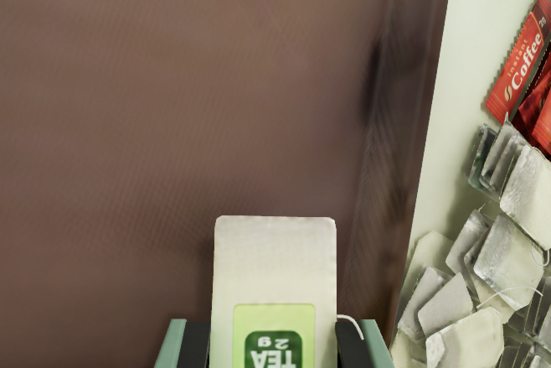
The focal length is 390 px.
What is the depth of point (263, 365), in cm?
11.9
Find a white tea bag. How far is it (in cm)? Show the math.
Pixel: (275, 361)
Edges: (211, 314), (350, 317)
Apparent size = √((350 − 211)² + (317 − 314)²) = 139 px
Physical size ≈ 4.1 cm
Depth = focal length × physical size / apparent size = 390 × 4.1 / 139 = 11.5 cm
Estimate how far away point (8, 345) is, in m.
0.138
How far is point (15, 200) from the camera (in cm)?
13.6
